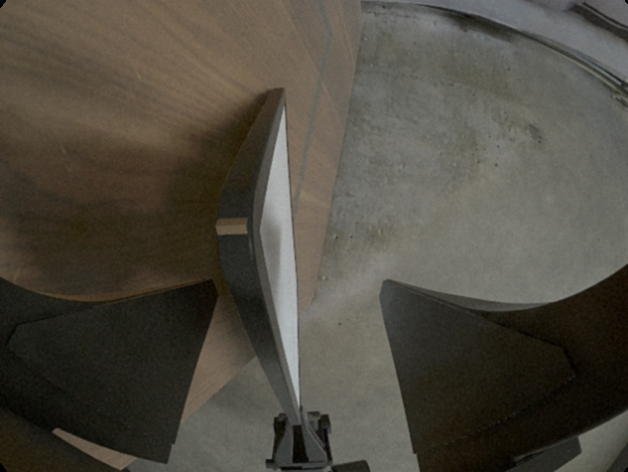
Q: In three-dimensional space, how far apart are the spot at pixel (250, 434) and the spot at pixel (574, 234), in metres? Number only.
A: 1.067
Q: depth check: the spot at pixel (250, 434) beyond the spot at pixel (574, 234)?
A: Yes
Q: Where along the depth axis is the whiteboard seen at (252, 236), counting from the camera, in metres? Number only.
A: 0.070
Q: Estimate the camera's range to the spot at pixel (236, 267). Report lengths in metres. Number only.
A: 0.072
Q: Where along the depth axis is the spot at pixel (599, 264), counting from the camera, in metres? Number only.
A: 0.417
